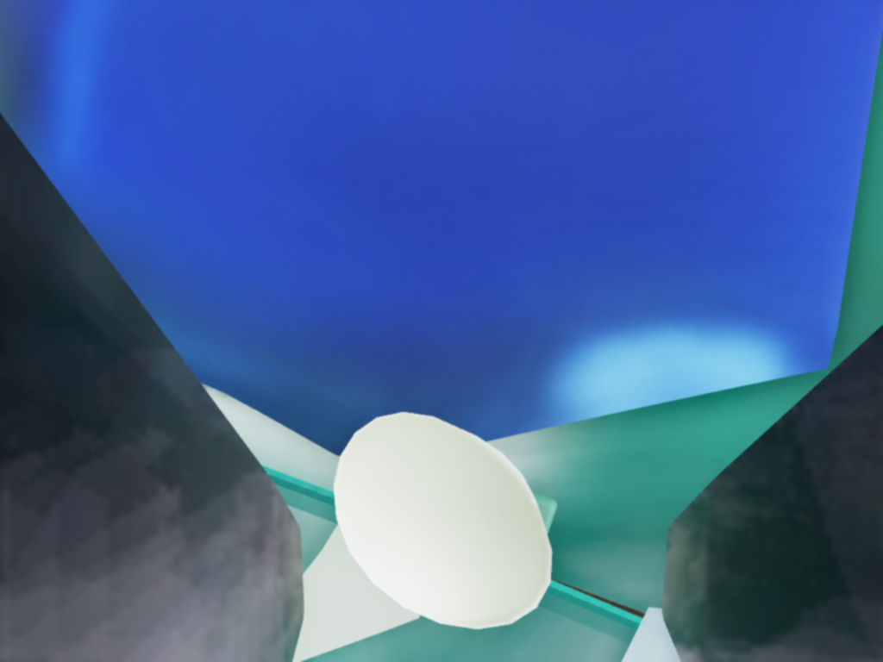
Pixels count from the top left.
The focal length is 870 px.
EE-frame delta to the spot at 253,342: Left: 3.7cm; up: 1.2cm; forward: 5.2cm.
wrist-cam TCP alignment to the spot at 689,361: Right: 3.6cm; up: 1.0cm.
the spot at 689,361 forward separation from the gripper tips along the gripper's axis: 4.6cm.
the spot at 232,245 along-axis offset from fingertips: 5.7cm.
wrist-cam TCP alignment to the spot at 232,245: Left: 4.0cm; up: 2.8cm.
